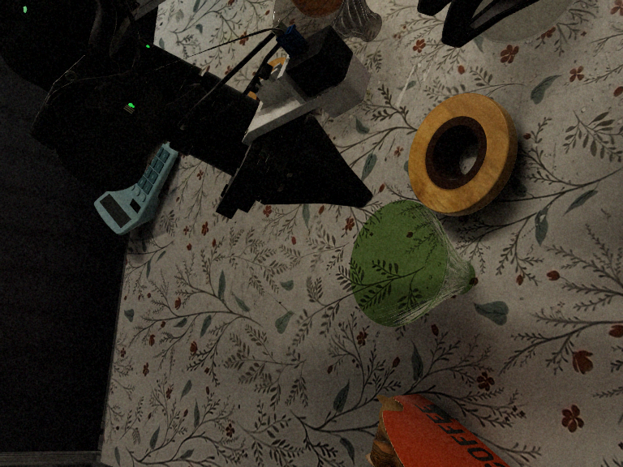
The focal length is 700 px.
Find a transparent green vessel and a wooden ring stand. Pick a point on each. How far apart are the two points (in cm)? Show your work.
Transparent green vessel: pixel (404, 238), depth ≈ 55.9 cm
Wooden ring stand: pixel (456, 125), depth ≈ 57.2 cm
Gap in the image plane ≈ 10.4 cm
Depth gap = 57.2 - 55.9 = 1.3 cm
Distance = √(gap in the image plane² + depth gap²) = √(10.4² + 1.3²) = 10.5 cm
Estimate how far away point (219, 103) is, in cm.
48.7
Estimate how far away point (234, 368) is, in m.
0.787
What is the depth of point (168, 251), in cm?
94.7
